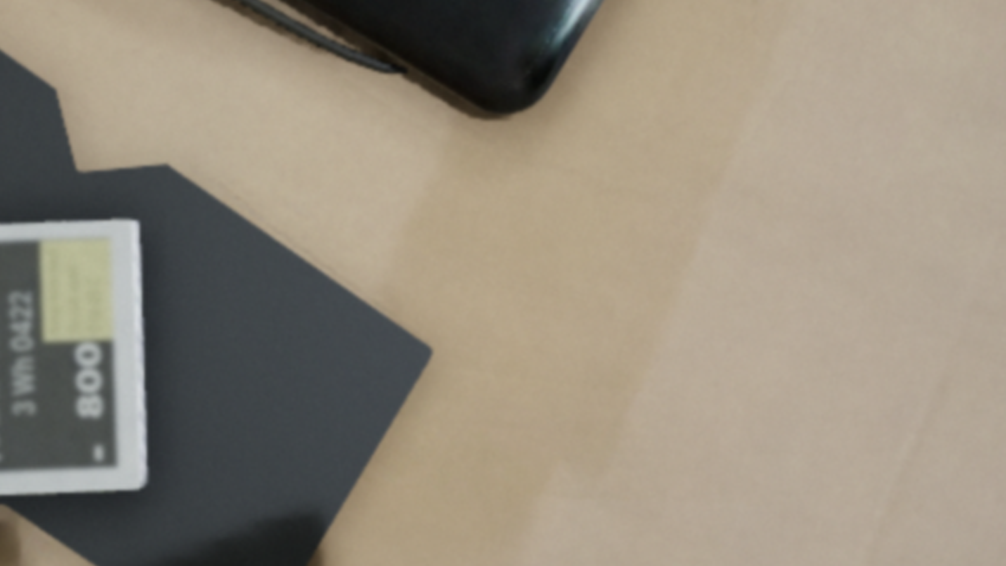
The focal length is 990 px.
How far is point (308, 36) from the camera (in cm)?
19.2
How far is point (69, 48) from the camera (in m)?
0.19
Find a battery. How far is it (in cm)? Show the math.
Position in the image: (53, 287)
Opposite edges: (47, 222), (55, 491)
Apparent span = sqrt((55 - 47)**2 + (491 - 222)**2) = 269 px
Actual span ~ 5.0 cm
Depth = focal length * actual span / apparent span = 990 * 5.0 / 269 = 18.4 cm
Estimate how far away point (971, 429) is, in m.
0.20
